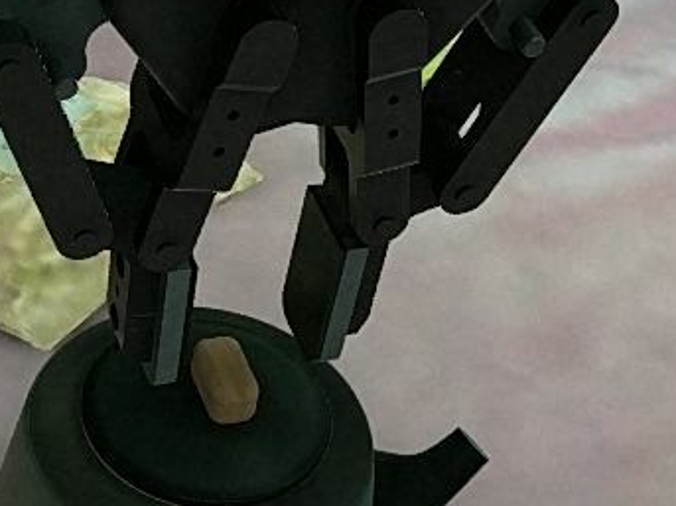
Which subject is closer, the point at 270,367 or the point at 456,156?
the point at 456,156

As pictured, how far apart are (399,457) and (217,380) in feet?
0.185

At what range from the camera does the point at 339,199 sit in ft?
1.322

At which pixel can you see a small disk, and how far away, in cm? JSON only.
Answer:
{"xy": [221, 451], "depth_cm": 42.6}

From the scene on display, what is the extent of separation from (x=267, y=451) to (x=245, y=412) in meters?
0.010

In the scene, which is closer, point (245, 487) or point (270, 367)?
point (245, 487)

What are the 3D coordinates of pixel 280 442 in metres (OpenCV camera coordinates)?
(-0.013, 0.044, 0.433)

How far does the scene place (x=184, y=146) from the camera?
36.0 cm

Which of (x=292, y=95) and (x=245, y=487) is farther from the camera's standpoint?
(x=245, y=487)

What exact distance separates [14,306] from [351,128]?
177 mm

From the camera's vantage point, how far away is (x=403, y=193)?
0.394 m

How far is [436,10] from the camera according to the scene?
0.363 m

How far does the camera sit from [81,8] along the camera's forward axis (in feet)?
1.117

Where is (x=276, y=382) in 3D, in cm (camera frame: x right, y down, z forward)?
(-1.5, 3.1, 44.6)

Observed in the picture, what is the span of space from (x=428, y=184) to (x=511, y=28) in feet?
0.133

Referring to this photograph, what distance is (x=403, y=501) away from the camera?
17.80 inches

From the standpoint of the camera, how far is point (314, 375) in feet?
1.491

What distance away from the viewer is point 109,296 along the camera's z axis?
16.08 inches
